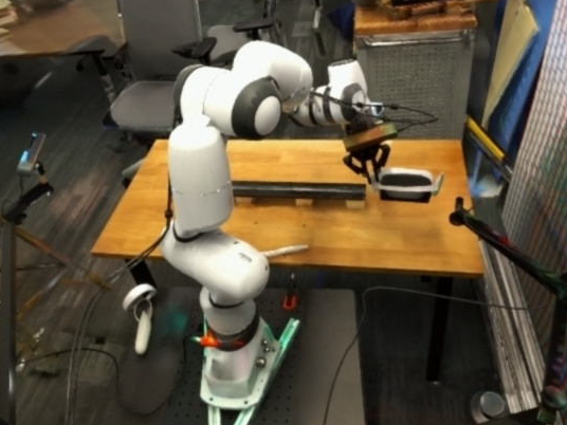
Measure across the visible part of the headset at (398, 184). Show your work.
Physical size ≈ 18.8 cm
Opposite edges: (371, 183), (440, 187)
Size in the image = √((440 - 371)² + (187 - 183)²) = 69 px
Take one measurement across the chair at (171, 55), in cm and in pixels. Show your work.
Physical size ≈ 60.1 cm
Opposite edges: (110, 45), (210, 62)
Size in the image = √((210 - 110)² + (62 - 45)²) = 101 px
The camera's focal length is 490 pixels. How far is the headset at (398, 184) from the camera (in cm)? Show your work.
Depth = focal length × physical size / size in the image = 490 × 18.8 / 69 = 133.5 cm
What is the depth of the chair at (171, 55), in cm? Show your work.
Depth = focal length × physical size / size in the image = 490 × 60.1 / 101 = 291.6 cm
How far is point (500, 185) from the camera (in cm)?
261.0
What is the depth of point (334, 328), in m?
1.271
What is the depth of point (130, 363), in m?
1.268
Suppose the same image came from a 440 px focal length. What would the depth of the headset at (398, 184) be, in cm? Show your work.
Depth = focal length × physical size / size in the image = 440 × 18.8 / 69 = 119.9 cm
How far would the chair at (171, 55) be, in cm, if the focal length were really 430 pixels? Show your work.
Depth = focal length × physical size / size in the image = 430 × 60.1 / 101 = 255.9 cm
